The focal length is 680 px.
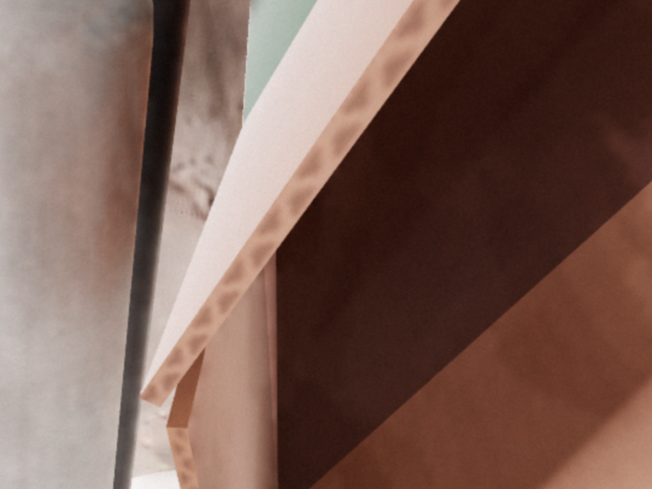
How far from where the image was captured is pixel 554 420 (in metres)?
0.15

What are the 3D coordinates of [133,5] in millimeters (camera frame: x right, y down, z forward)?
(-58, -71, 208)

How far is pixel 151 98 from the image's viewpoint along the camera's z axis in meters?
0.29

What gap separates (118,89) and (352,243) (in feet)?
0.37

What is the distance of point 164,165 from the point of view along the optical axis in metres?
0.32

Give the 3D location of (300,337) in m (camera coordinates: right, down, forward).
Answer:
(-0.011, 0.040, 0.286)

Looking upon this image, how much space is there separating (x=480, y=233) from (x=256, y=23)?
0.285ft

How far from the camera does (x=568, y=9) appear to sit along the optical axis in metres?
0.22

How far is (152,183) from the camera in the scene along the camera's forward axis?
1.045ft

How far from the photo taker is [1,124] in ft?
0.64

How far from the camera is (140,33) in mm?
213

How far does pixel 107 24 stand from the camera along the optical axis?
0.20m

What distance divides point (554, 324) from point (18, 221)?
0.16 meters

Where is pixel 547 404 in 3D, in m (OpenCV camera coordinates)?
(0.050, 0.036, 0.155)

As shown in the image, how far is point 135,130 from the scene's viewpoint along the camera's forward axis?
0.766ft
